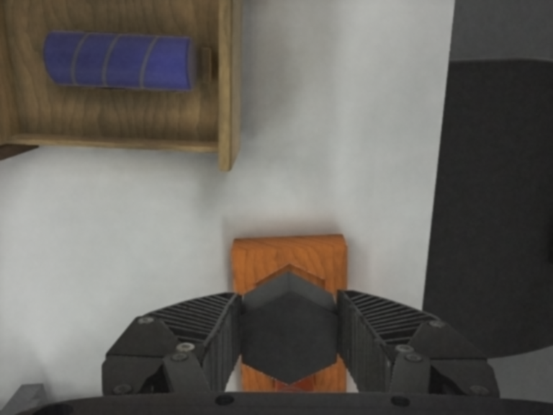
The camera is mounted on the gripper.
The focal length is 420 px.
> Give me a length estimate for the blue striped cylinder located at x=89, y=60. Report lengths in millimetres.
66
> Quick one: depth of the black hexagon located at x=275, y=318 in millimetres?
169
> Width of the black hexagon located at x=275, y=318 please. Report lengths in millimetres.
39
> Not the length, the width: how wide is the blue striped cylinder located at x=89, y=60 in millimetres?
24
